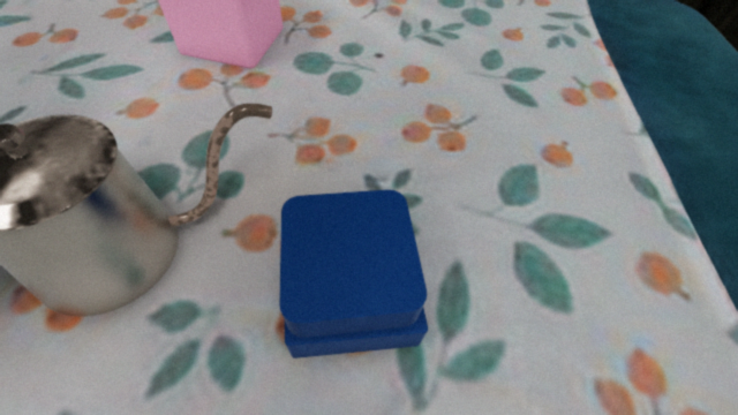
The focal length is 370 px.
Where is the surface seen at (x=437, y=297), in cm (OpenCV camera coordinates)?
(3.8, 5.0, 20.4)

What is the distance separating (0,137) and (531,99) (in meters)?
0.333

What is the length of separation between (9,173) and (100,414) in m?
0.110

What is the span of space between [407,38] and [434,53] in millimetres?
34

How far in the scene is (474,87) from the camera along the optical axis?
1.043ft

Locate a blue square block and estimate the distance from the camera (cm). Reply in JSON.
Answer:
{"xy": [370, 250], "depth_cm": 16.8}

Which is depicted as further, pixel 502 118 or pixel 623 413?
pixel 502 118

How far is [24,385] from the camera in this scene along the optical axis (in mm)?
170

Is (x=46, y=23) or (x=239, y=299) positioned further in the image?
(x=46, y=23)

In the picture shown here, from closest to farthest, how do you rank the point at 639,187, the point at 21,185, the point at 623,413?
the point at 21,185 < the point at 623,413 < the point at 639,187

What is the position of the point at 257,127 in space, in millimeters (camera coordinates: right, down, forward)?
(-84, -60, 277)

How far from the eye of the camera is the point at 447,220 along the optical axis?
23.5 cm

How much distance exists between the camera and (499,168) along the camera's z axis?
263 mm

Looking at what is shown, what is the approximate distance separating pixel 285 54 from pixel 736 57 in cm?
44.9

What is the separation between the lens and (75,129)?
0.163 m

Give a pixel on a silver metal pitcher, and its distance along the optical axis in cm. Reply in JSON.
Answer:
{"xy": [68, 274], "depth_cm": 16.4}

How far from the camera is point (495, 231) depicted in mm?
232

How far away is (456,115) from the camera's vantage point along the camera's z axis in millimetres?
295

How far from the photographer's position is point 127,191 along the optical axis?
0.170m
